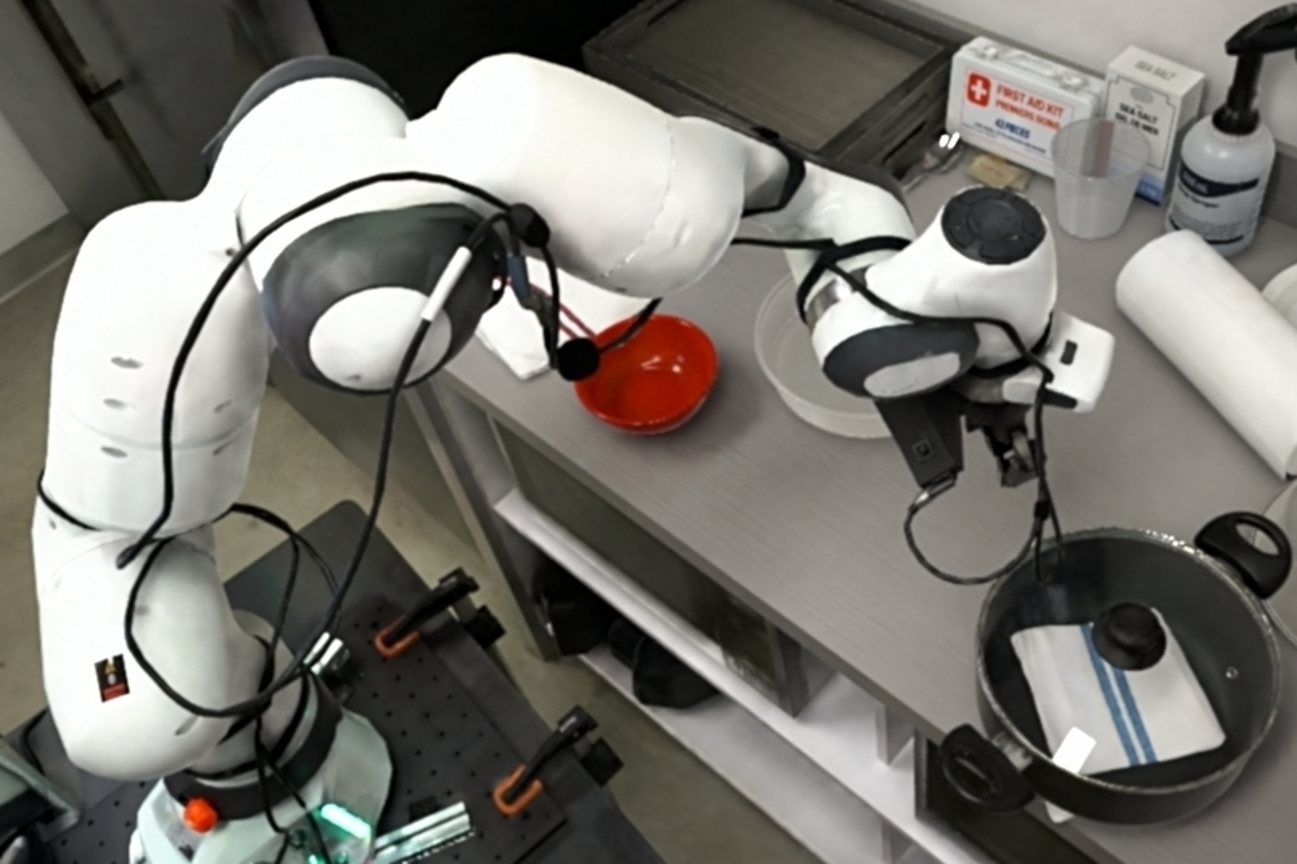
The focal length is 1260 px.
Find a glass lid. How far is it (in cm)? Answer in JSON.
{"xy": [1128, 692], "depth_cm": 102.0}
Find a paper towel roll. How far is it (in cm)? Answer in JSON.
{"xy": [1206, 340], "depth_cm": 131.4}
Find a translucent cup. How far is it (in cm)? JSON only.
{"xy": [1091, 158], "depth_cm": 154.9}
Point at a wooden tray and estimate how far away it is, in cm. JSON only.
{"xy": [922, 94], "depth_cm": 164.1}
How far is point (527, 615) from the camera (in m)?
2.17
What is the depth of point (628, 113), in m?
0.69
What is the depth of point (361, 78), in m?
0.70
